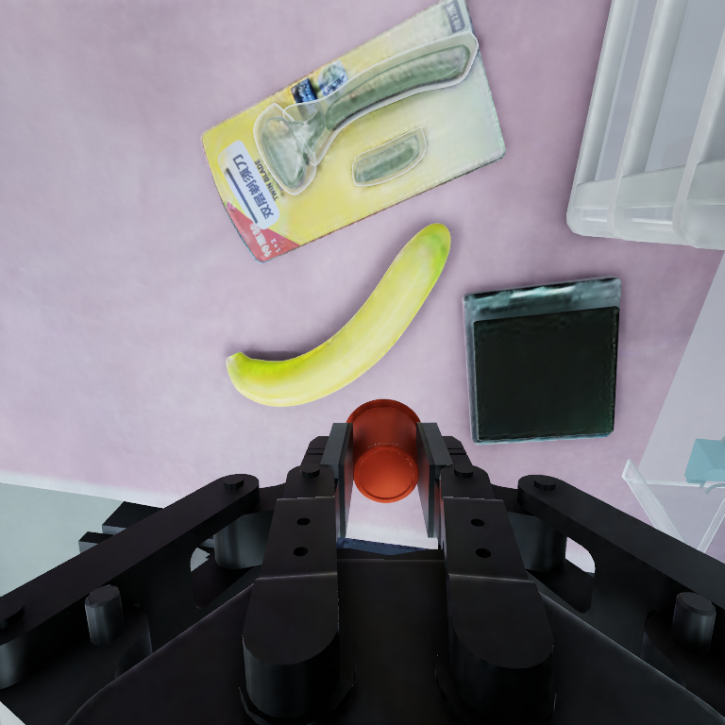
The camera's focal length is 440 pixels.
Query: Compute the depth of point (650, 139) in camera coordinates. I need it in centimetres. Use a full sentence.
Result: The picture puts point (650, 139) at a depth of 22.5 cm.
Query: Compute the depth of the small red cup at (379, 451) in camera coordinates. I need it in centimetres. Use a full sentence.
Result: The picture puts the small red cup at (379, 451) at a depth of 14.2 cm.
Query: Compute the depth of point (87, 478) in camera coordinates. I need it in centimetres. Use a full sentence.
Result: The picture puts point (87, 478) at a depth of 40.5 cm.
Query: Compute the depth of the yellow banana at (399, 290) in camera coordinates. I need it in centimetres. Use a full sentence.
Result: The picture puts the yellow banana at (399, 290) at a depth of 29.7 cm.
Query: Compute the depth of the yellow razor package at (309, 150) in camera coordinates. I need it in centimetres. Use a full sentence.
Result: The picture puts the yellow razor package at (309, 150) at a depth of 28.9 cm.
Query: Compute the depth of point (504, 552) in camera coordinates. I need it in centimetres. Use a full sentence.
Result: The picture puts point (504, 552) at a depth of 7.4 cm.
Query: What's the z-distance of point (213, 358) from the camera? I need it in centimetres. Use a full sentence.
Result: Measured from the camera, point (213, 358) is 35.7 cm away.
Query: Point (419, 405) vs point (305, 496), which is nearer the lens? Use a full sentence.
Result: In the depth comparison of point (419, 405) and point (305, 496), the closer one is point (305, 496).
